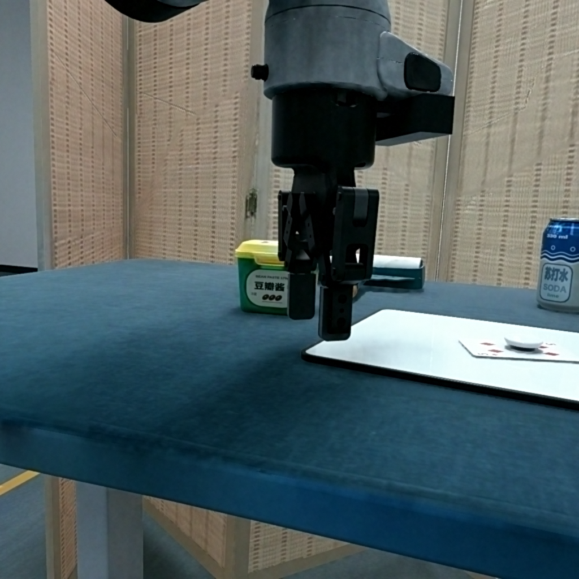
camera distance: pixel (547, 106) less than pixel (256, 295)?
Nope
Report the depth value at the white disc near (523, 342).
43.1 cm
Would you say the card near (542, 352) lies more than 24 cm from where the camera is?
Yep
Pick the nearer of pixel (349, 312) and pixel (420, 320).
Pixel (349, 312)
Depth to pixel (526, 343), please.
43.0 cm
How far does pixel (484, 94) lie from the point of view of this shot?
116.3 cm
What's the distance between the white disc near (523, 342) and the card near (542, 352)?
2.0 cm
